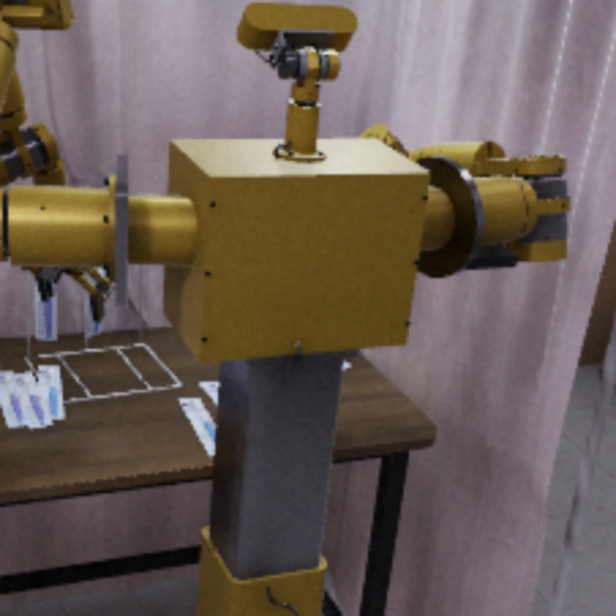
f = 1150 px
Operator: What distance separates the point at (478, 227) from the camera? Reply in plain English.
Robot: About 1.63m from the camera.
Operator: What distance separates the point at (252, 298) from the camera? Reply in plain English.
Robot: About 1.51m from the camera.
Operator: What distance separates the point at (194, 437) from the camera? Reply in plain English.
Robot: About 2.11m from the camera.
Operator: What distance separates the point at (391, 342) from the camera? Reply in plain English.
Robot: About 1.62m from the camera.
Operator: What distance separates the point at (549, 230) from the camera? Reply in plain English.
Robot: About 1.79m from the camera.
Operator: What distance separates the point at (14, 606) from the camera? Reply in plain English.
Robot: About 2.77m from the camera.
